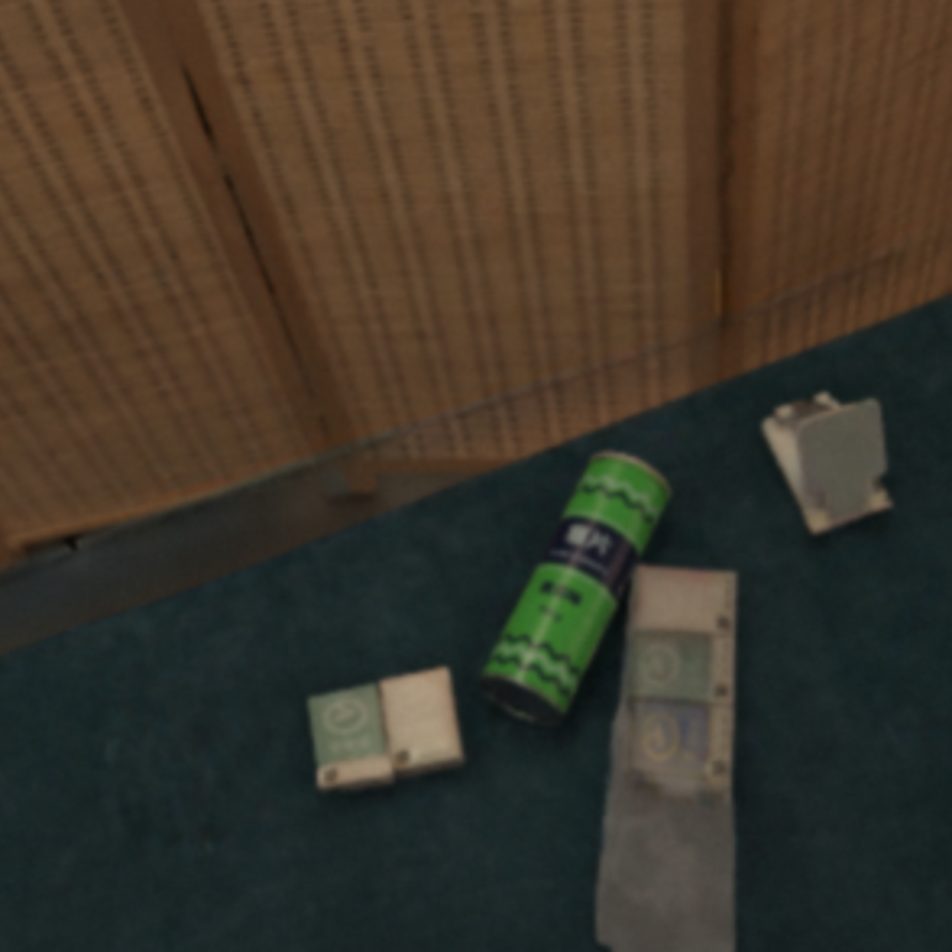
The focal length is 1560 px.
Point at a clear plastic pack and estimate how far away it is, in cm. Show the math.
Pixel: (665, 652)
Edges: (605, 778), (731, 779)
Apparent span = √((731 - 605)² + (779 - 778)²) = 126 px
Real span ≈ 8.7 cm
Depth = focal length · real span / apparent span = 1560 · 8.7 / 126 = 107.7 cm
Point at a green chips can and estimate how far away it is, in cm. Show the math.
Pixel: (568, 613)
Edges: (513, 711), (634, 469)
Apparent span = √((634 - 513)² + (711 - 469)²) = 271 px
Real span ≈ 20.2 cm
Depth = focal length · real span / apparent span = 1560 · 20.2 / 271 = 116.3 cm
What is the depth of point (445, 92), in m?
1.467
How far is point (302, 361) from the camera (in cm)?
187.5
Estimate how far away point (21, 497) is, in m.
2.030
